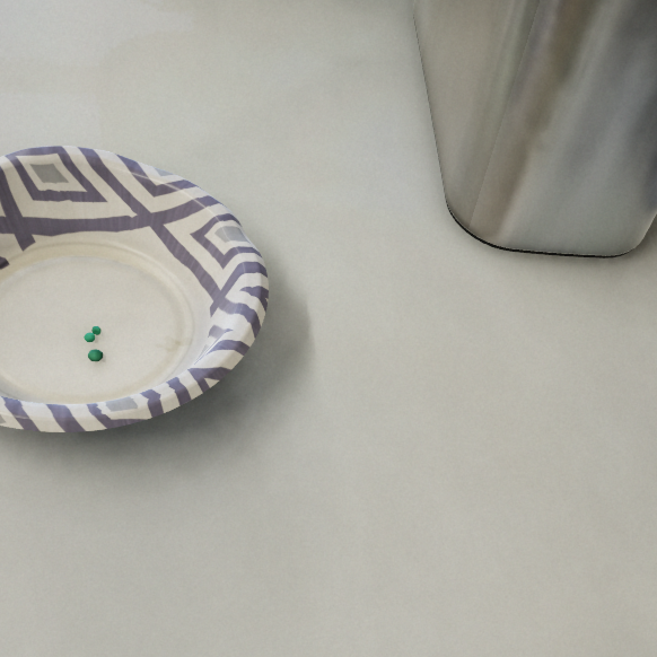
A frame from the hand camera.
Prompt: How much is the distance from the patterned paper bowl near column 14, row 325 to the steel bin near column 596, row 84?
Options: 18.3 centimetres | 27.5 centimetres
Response: 27.5 centimetres

Prompt: Camera distance of the steel bin near column 596, row 84?
Options: 40.0 centimetres | 165.3 centimetres | 81.3 centimetres
Response: 40.0 centimetres

Prompt: Distance of the patterned paper bowl near column 14, row 325 from the lens?
Options: 40.8 centimetres | 24.3 centimetres
Response: 40.8 centimetres

